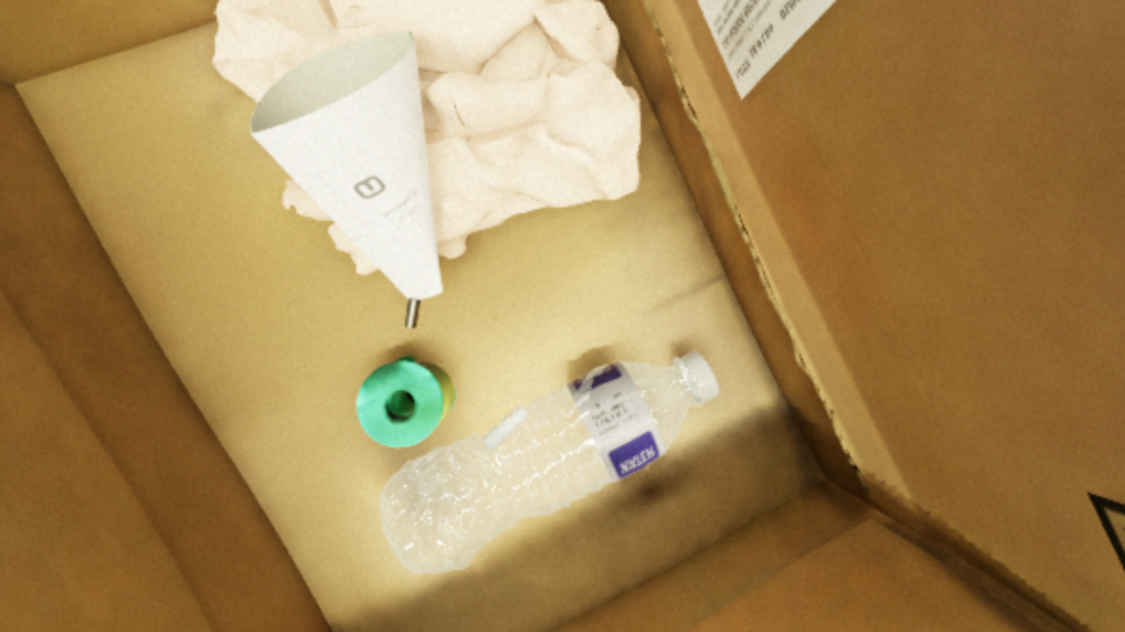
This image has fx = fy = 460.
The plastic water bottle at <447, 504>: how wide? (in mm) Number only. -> 63
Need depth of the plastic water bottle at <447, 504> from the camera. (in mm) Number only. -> 252
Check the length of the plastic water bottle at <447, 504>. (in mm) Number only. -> 192
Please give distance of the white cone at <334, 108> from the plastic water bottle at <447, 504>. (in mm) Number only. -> 201
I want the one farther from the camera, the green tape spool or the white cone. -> green tape spool
